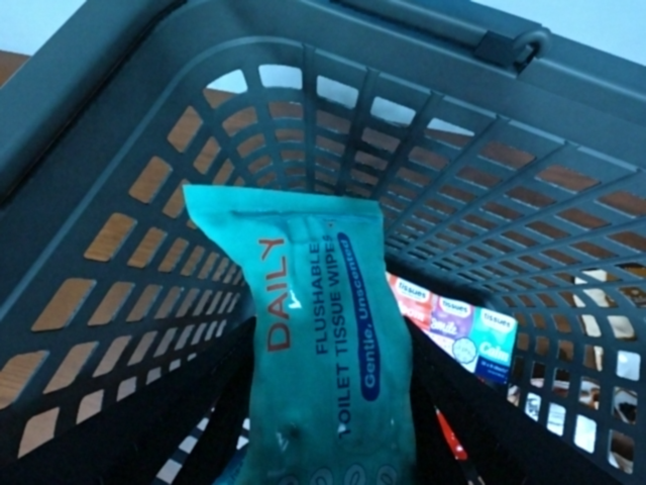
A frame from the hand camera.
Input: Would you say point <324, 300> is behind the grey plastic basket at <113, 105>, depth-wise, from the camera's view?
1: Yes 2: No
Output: 2
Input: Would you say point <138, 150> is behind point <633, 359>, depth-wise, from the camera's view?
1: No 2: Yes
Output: 1
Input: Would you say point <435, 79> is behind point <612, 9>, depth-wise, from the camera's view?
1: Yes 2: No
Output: 2
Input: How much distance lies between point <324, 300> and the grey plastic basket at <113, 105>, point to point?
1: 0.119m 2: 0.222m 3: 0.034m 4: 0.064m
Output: 1
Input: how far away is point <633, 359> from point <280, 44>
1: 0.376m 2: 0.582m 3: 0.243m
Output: 2
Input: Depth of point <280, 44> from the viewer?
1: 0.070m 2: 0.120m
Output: 2
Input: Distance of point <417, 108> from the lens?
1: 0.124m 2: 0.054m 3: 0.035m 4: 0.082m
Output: 1
